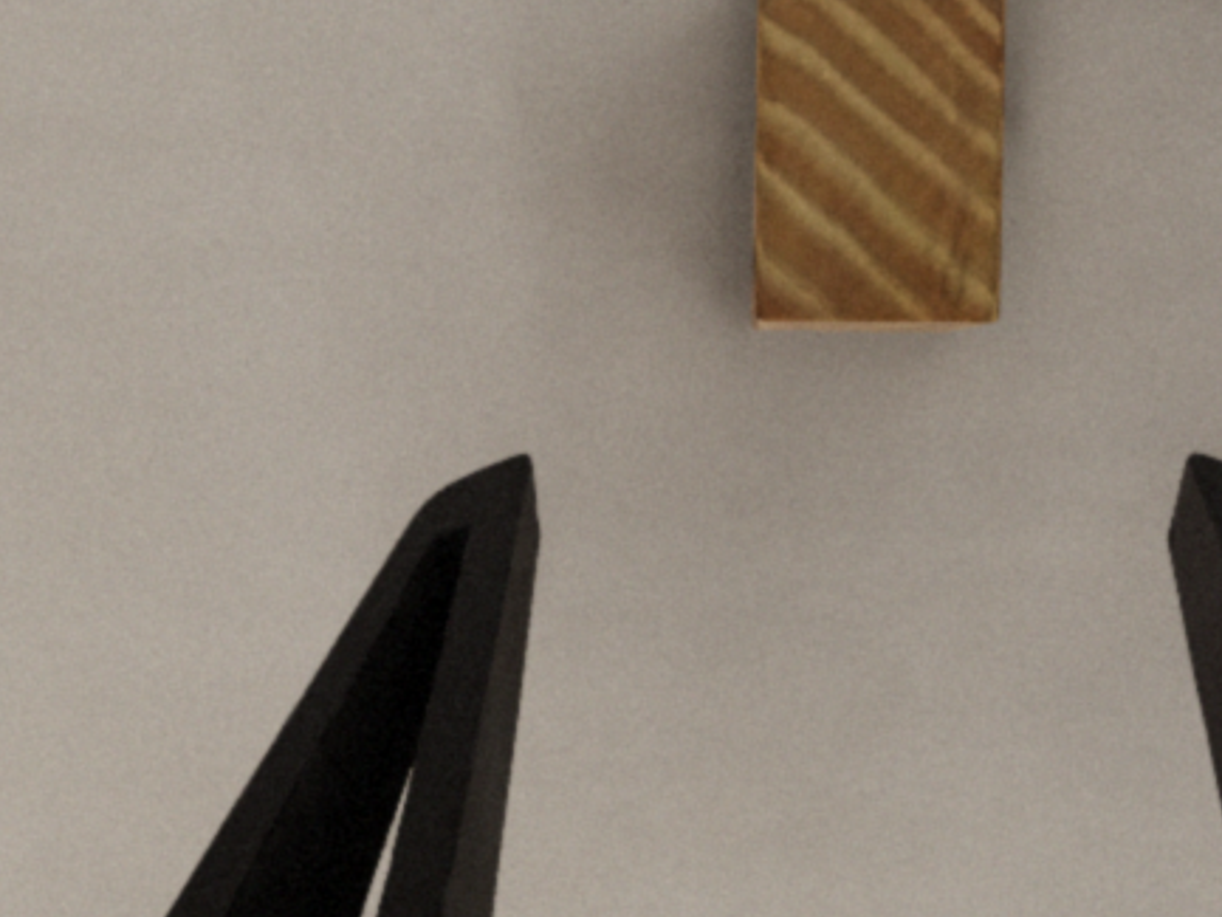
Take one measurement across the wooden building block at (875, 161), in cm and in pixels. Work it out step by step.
Real span ≈ 2.4 cm
Opposite edges: (753, 160), (1001, 164)
Span in the image = √((1001 - 753)² + (164 - 160)²) = 248 px
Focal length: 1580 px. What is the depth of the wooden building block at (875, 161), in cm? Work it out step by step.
Depth = focal length × real span / span in the image = 1580 × 2.4 / 248 = 15.3 cm
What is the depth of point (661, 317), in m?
0.19
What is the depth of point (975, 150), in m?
0.16
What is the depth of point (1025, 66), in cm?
16.4
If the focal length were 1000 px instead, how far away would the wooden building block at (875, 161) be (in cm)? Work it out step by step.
Depth = focal length × real span / span in the image = 1000 × 2.4 / 248 = 9.7 cm
